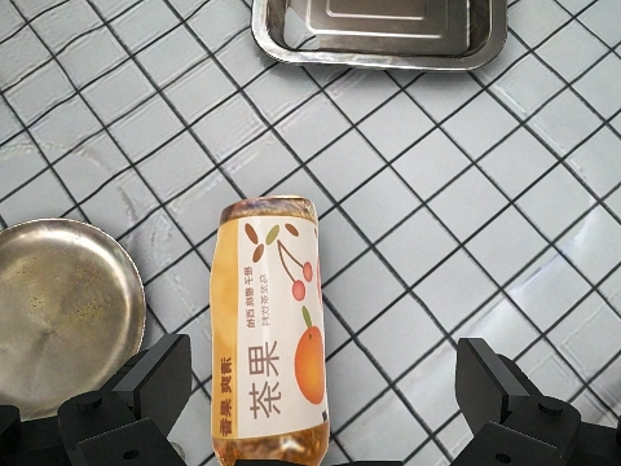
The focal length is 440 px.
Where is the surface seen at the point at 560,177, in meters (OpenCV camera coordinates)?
(0.175, -0.038, 0.300)

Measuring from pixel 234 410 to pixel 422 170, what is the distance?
0.197 m

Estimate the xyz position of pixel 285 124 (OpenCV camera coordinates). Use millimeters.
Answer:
(-18, -79, 325)

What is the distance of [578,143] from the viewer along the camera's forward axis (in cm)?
30.4

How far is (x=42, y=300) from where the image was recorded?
30.5cm

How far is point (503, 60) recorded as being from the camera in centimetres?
32.5

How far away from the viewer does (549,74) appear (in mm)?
318

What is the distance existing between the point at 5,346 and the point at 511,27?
0.419 metres

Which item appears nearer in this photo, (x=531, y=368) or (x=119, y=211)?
(x=531, y=368)

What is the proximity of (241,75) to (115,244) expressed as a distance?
0.493 ft

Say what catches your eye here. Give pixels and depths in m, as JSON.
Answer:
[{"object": "fruit drink bottle", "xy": [273, 237], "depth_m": 0.242}]

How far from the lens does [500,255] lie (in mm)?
292

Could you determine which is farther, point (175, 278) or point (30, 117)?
point (30, 117)

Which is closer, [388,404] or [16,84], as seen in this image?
[388,404]

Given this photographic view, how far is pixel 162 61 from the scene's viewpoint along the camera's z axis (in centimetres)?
34.4

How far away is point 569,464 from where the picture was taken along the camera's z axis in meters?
0.090

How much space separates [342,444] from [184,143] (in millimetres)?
230

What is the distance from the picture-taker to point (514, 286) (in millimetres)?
286
